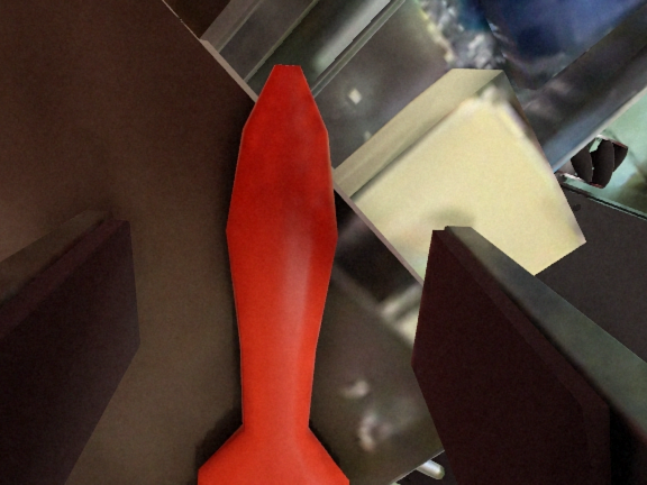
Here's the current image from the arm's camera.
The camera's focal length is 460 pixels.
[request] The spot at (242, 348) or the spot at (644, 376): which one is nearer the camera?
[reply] spot at (644, 376)
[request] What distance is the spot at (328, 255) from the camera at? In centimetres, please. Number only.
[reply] 8.0
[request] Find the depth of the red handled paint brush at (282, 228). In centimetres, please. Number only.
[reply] 7.6
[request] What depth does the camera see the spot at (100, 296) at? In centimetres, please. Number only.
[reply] 5.8
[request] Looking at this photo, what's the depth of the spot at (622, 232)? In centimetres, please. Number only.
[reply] 63.4
